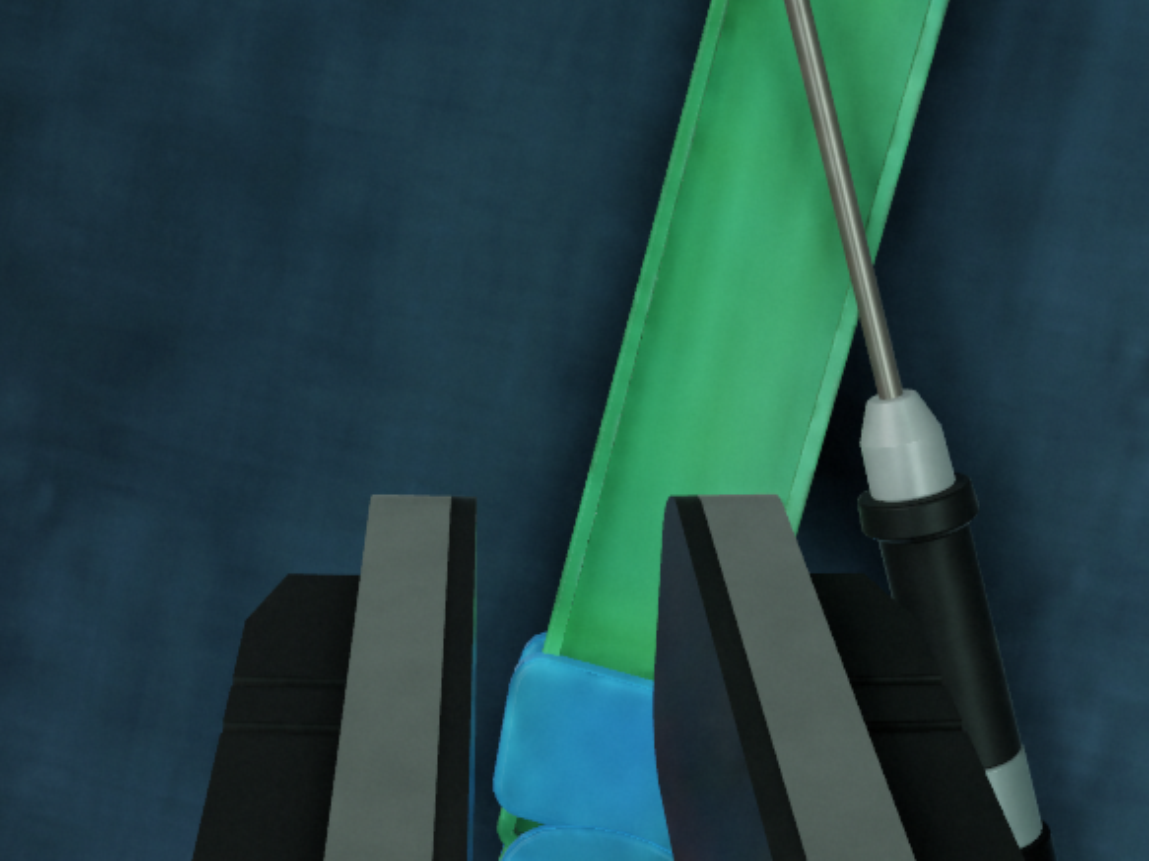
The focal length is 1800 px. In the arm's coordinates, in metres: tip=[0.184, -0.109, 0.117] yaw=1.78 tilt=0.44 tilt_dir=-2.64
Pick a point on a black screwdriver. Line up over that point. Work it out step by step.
Black screwdriver: at (929, 505)
Going straight down, the gripper lands at: (633, 469)
Error right in the picture: about 0.035 m
Error up in the picture: about -0.002 m
Picture right, in the arm's axes = (cos(yaw), sin(yaw)) = (cos(1.78), sin(1.78)) = (-0.208, 0.978)
Picture up, in the arm's axes = (-sin(yaw), cos(yaw)) = (-0.978, -0.208)
Move = error right * picture right + error up * picture up = 0.035 * (-0.208, 0.978) + (-0.002) * (-0.978, -0.208) = (-0.005, 0.035) m
New position = tip + move = (0.184, -0.109) + (-0.005, 0.035) = (0.179, -0.074) m
Distance to move = sqrt((-0.005)^2 + 0.035^2) = 0.035 m
Lined up before the move (within 0.02 m)? 0.035 >= 0.02, so no
